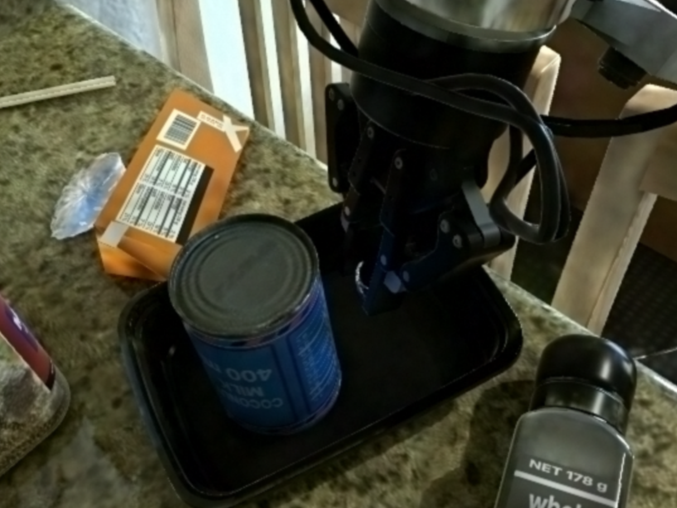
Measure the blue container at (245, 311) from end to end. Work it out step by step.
Physical size: about 13.0 cm
Edges: (216, 221), (316, 423)
Apparent size = sqrt((316 - 216)^2 + (423 - 221)^2) = 225 px
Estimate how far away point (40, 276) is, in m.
0.54
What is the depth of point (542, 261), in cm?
163.8
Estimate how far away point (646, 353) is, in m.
1.47
